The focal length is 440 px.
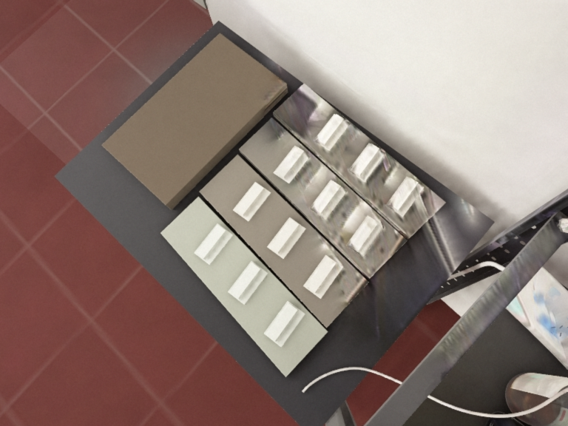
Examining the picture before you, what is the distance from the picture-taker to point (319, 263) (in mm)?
701

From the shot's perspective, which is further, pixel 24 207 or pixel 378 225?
pixel 24 207

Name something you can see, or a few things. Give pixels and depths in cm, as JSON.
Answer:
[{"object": "flat carton", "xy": [161, 150], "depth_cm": 76.2}, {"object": "charging cable", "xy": [500, 416], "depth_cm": 52.9}, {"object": "flat rectangular panel", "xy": [390, 200], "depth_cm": 71.6}]

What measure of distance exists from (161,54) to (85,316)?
41.63 inches

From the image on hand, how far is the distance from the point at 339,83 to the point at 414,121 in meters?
0.18

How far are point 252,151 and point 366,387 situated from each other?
950mm

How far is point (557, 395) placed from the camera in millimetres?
506

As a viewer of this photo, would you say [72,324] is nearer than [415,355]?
No

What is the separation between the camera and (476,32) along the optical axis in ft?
1.66

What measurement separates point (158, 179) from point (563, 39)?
59.2 centimetres

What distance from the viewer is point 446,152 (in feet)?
2.45

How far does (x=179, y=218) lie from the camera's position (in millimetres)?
741

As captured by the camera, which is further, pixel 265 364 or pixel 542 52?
pixel 265 364

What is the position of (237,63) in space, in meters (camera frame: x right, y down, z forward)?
(-0.085, -0.271, 0.799)

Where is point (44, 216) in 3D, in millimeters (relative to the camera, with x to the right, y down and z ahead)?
(-891, 12, 1630)

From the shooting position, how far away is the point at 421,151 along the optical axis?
0.81 meters

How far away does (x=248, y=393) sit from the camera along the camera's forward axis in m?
1.40

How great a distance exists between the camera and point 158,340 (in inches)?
57.86
